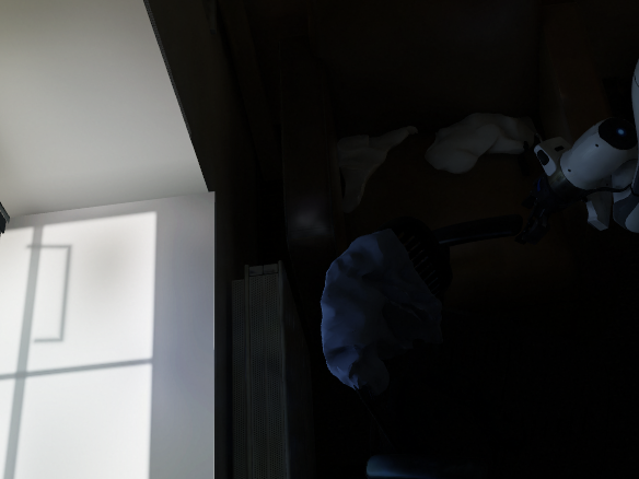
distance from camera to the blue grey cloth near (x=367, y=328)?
186 cm
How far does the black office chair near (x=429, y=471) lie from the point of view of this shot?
185 cm
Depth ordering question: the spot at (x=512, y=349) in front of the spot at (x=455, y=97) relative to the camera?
yes
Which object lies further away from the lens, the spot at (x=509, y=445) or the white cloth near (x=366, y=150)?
the white cloth near (x=366, y=150)
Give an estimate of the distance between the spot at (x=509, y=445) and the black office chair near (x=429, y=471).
37 cm
